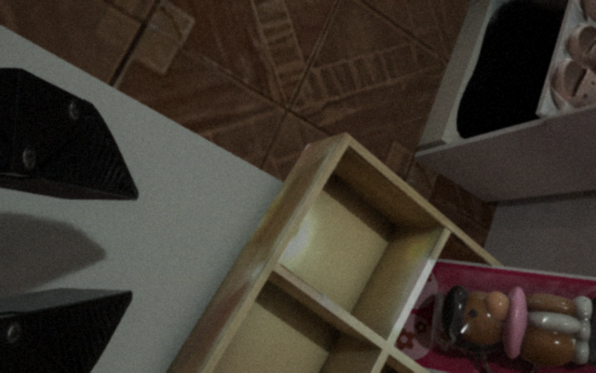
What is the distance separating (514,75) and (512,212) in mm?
387

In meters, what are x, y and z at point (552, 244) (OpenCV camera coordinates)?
(0.644, 0.147, 1.403)

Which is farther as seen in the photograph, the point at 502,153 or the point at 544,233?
the point at 544,233

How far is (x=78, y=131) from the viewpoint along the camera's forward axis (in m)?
0.155

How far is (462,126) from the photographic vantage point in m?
1.467

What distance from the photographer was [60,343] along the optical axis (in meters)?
0.146

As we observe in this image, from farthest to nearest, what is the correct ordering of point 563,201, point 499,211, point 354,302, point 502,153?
point 499,211 > point 563,201 > point 502,153 > point 354,302

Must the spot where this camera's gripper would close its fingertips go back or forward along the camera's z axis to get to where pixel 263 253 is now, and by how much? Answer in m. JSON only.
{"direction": "forward", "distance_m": 0.065}

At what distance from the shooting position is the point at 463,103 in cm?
148.5

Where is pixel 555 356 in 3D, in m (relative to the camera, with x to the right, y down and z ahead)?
(0.122, 0.081, 0.263)

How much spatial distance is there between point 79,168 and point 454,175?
148.6cm

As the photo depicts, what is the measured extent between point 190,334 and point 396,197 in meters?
0.125

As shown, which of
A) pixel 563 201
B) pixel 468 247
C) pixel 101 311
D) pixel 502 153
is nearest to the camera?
pixel 101 311

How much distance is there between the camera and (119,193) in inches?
7.07

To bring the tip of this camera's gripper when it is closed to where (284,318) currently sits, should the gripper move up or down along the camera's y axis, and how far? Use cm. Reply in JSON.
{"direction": "down", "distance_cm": 5.0}

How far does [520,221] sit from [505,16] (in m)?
0.562

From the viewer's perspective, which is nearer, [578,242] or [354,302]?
[354,302]

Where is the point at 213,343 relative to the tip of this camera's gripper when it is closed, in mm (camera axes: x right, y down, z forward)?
(33, 47, 44)

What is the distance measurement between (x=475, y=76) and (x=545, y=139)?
14.39 inches

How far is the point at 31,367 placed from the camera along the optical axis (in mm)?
132

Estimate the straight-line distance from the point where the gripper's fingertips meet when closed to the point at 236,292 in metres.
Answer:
0.080

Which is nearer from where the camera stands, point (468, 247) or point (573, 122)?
point (468, 247)

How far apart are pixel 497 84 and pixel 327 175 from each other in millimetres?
1301

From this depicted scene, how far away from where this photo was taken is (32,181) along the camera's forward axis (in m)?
0.138

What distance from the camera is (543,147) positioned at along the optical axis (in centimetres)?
123.3

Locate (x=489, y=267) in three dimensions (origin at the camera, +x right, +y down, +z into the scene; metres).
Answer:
(0.103, 0.043, 0.299)

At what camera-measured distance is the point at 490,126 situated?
55.91 inches
